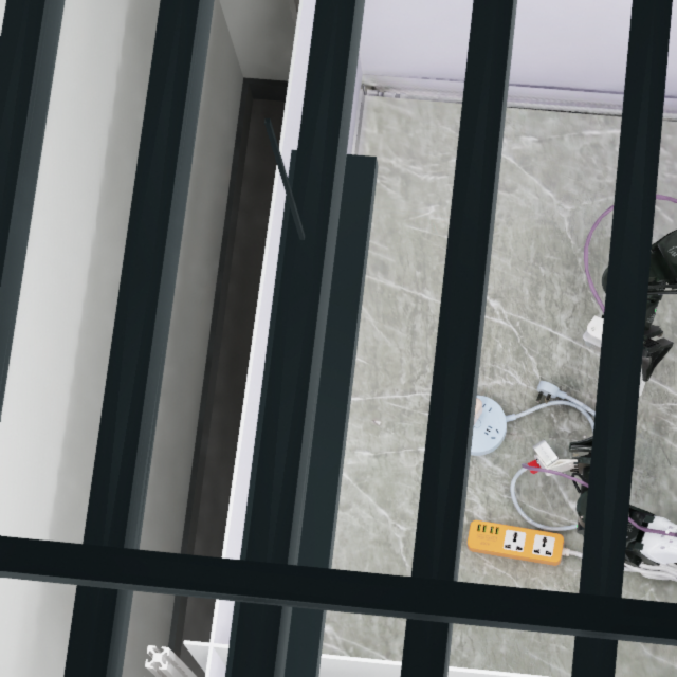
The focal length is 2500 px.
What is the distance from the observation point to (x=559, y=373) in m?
4.319

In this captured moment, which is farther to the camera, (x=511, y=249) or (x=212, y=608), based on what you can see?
(x=212, y=608)

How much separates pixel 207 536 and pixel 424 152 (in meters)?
1.049

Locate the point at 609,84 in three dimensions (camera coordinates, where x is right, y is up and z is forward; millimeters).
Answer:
(486, 455, 4469)

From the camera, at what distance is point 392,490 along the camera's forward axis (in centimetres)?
428.7

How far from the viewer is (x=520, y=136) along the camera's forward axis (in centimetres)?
444.1

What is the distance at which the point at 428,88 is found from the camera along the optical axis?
4.511 meters

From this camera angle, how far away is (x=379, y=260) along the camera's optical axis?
4.400 meters

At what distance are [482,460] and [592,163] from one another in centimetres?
57.2

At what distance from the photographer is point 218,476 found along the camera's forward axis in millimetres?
5100

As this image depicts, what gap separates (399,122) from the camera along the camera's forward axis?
4466 millimetres

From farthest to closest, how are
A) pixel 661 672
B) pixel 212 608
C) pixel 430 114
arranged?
pixel 212 608, pixel 430 114, pixel 661 672

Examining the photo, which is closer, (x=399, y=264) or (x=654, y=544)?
(x=654, y=544)

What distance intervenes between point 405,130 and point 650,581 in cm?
91.5

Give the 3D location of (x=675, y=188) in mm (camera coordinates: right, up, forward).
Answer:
(593, 263, 4392)

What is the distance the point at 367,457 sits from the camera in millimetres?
4306

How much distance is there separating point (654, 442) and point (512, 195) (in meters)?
0.510
